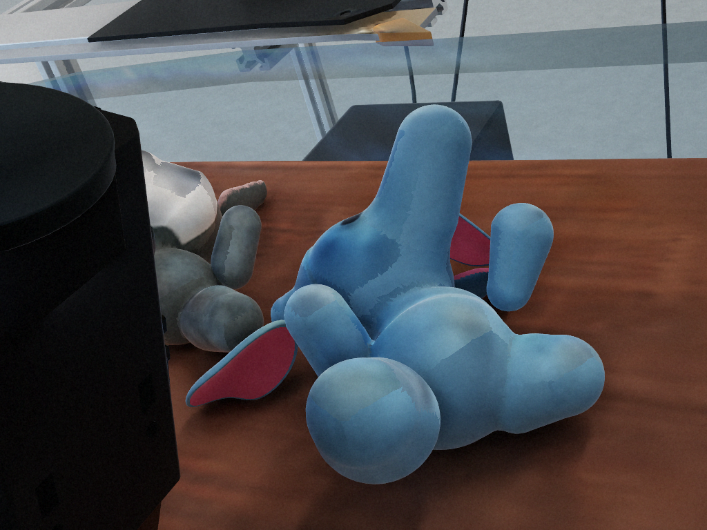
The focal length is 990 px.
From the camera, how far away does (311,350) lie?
0.19m

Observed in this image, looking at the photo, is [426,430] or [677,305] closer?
[426,430]

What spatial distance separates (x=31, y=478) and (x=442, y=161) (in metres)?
0.13

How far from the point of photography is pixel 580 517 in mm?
179

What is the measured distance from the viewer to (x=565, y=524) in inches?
7.02

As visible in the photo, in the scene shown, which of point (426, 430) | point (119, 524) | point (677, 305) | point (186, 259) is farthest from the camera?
point (186, 259)

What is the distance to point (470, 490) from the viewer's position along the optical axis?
0.19 metres

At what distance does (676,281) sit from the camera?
0.23 m

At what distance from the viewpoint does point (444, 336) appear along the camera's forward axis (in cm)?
18.4

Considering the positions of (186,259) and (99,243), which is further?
(186,259)

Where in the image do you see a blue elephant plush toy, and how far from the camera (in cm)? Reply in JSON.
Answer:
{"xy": [392, 310], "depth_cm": 20.2}

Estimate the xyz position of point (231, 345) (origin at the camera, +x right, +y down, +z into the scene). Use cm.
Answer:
(-2.9, 1.9, 23.4)

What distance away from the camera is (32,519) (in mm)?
94

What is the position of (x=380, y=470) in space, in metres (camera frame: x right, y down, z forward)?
(0.005, 0.036, 0.172)

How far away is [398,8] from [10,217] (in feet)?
1.30

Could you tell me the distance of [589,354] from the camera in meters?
0.19

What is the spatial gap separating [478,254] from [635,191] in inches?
2.04

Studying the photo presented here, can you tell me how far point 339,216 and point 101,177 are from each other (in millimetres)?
206
